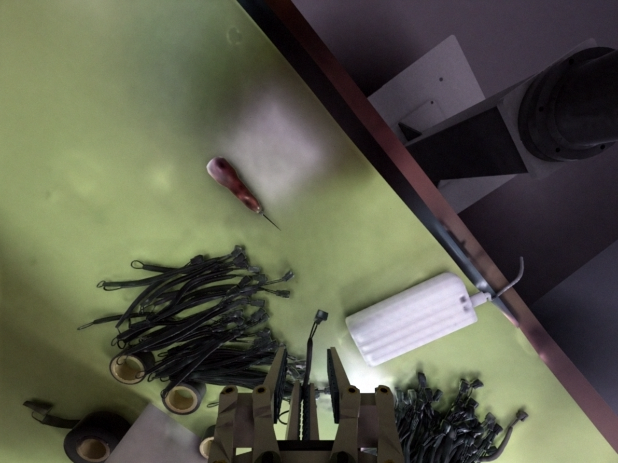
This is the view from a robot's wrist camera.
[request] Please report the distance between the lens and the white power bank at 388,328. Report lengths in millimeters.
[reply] 259
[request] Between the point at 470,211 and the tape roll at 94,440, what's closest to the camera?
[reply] tape roll at 94,440
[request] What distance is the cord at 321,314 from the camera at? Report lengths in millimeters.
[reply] 166
